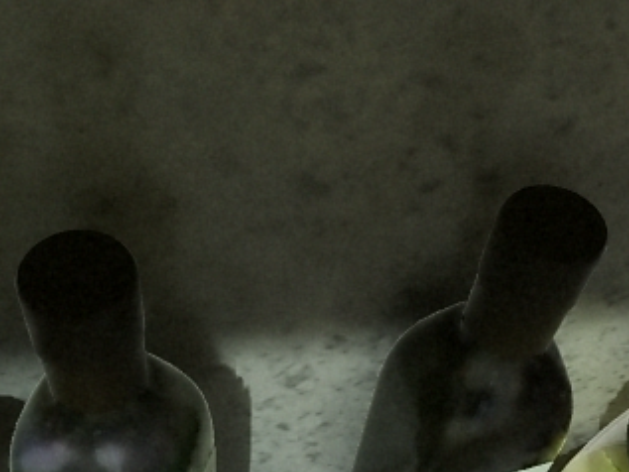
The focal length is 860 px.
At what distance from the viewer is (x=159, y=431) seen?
250 mm

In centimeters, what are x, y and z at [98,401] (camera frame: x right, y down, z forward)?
(-5.9, 4.5, 23.1)

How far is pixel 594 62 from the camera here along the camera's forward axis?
0.821ft

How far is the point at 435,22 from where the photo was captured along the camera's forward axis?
232mm

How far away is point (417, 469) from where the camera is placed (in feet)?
0.96

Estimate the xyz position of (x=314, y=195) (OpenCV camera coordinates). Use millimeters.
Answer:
(0, -12, 273)

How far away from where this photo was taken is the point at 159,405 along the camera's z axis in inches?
9.91

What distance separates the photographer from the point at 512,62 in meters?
0.25

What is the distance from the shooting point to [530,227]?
0.765 feet

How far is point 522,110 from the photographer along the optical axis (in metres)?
0.26

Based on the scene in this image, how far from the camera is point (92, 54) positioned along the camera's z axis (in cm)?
22.2
